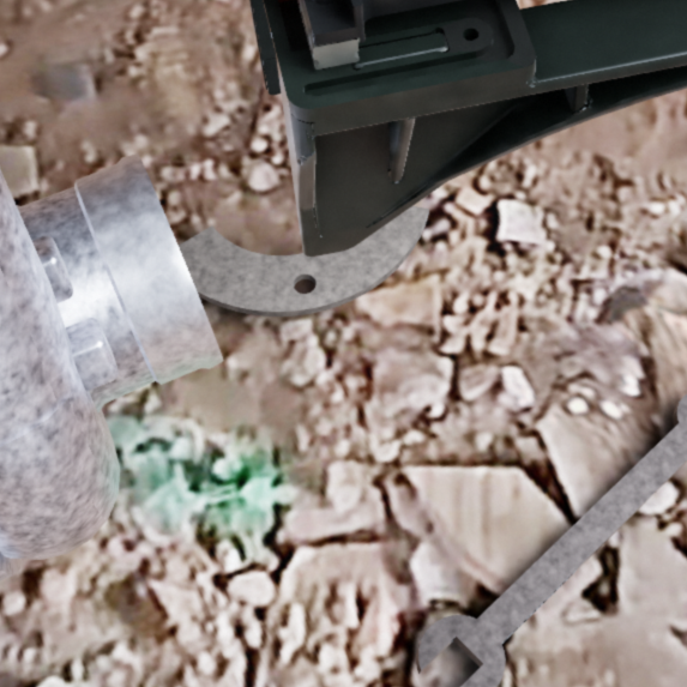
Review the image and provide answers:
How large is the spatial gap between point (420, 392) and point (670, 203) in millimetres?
105

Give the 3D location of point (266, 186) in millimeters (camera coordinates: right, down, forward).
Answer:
(-25, -50, 484)

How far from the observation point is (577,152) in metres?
0.49

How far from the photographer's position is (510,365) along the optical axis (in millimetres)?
448

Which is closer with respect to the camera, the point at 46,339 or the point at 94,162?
the point at 46,339

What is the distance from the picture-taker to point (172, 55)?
20.16 inches

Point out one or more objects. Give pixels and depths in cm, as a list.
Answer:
- small grey wrench (628, 492): 42.2 cm

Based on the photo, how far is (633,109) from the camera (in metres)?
0.50

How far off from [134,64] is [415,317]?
5.38 inches

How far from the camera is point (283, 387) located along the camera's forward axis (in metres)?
0.45

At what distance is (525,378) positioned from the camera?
44.6cm

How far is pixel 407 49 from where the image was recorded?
30.2 centimetres

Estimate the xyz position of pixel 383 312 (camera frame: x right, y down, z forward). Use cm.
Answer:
(1.2, -1.0, 46.0)

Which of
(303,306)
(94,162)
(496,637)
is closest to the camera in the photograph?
(496,637)

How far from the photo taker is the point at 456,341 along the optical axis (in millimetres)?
454

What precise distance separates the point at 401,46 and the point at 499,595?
0.559 ft

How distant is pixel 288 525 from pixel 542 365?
90mm

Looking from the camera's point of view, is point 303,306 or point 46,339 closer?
point 46,339
